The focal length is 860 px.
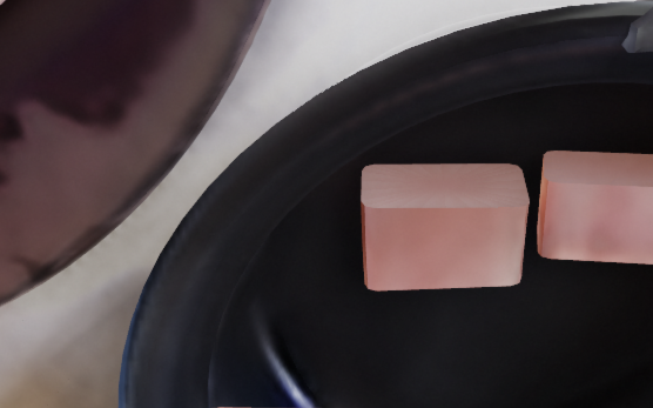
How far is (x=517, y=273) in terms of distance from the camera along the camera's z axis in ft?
0.678

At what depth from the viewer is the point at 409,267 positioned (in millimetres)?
206

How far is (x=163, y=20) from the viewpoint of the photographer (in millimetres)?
174

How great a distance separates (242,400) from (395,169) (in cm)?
6.9

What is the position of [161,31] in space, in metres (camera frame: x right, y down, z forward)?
(-0.032, -0.034, 0.175)

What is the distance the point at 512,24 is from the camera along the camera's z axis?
128mm

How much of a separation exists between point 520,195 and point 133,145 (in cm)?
8.8

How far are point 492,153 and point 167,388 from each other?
0.099 m

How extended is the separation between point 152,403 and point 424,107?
0.079 m

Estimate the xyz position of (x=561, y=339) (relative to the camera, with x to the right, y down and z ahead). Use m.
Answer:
(0.067, 0.038, 0.239)

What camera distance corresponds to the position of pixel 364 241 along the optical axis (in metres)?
0.204

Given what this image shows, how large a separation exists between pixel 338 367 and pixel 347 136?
4.50 inches

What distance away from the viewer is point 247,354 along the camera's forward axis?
21.8 centimetres

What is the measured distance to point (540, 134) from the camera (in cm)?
21.1

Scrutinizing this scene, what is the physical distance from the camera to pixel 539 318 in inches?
9.28

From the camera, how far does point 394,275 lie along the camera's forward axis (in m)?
0.208

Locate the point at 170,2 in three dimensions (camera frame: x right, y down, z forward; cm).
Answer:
(-3.0, -3.8, 17.2)
